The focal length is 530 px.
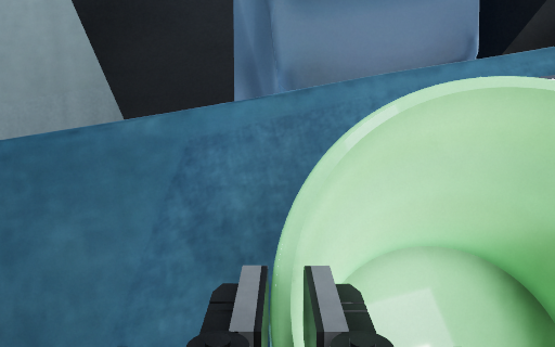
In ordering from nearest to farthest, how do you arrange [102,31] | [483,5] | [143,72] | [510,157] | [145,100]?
1. [510,157]
2. [102,31]
3. [143,72]
4. [145,100]
5. [483,5]

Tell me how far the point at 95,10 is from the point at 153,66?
0.108 m

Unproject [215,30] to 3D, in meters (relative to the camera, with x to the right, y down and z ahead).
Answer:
(-0.063, -0.143, 0.535)

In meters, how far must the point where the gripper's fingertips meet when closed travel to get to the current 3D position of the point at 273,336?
0.009

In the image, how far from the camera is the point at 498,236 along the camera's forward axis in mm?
238

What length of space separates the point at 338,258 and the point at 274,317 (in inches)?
3.58

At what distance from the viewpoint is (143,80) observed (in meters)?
0.594

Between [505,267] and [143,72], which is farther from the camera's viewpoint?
[143,72]

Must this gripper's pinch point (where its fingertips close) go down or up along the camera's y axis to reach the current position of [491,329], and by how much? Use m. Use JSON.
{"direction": "down", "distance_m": 0.035}

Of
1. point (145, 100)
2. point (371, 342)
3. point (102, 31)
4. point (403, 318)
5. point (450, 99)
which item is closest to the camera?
point (371, 342)

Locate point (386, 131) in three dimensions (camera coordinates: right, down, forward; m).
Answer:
(0.034, -0.013, 0.165)

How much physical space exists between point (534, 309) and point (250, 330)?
0.619ft

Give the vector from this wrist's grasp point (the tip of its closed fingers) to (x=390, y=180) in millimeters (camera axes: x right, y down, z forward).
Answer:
(39, -33, 58)

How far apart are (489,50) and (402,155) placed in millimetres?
626

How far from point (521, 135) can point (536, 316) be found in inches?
4.18

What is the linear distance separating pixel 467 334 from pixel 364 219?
8.1cm

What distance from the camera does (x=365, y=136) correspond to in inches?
6.20

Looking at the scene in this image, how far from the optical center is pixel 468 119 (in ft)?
0.581

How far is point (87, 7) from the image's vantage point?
1.531 ft

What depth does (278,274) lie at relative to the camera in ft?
0.452

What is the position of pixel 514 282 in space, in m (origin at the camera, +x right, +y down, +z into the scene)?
(0.112, 0.052, 0.252)

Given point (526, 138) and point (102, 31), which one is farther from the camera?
point (102, 31)

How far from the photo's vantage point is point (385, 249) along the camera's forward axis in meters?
0.256

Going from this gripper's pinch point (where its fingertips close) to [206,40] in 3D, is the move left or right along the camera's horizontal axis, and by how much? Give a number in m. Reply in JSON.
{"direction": "left", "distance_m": 0.075}

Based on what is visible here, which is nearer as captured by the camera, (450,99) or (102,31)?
(450,99)

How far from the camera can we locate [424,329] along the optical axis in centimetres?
24.3

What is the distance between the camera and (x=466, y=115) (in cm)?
17.5
